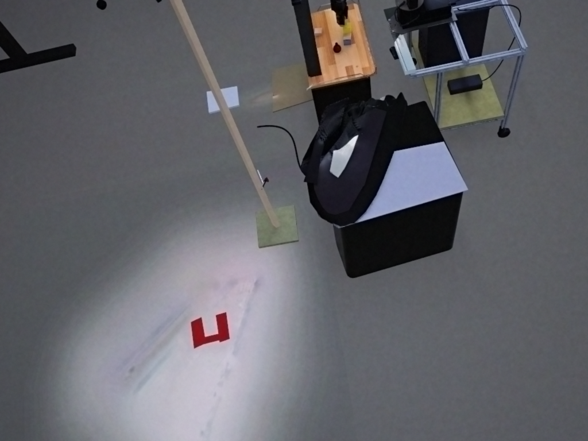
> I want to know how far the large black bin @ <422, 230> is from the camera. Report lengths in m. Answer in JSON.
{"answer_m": 2.04}
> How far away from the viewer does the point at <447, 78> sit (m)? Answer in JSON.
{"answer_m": 2.46}
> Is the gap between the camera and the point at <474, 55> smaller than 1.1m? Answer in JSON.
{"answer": false}
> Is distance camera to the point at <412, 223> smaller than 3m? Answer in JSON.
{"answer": true}
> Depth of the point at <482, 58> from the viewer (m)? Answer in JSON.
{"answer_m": 2.01}
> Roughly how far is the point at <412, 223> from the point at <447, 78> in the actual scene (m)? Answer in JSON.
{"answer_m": 0.86}
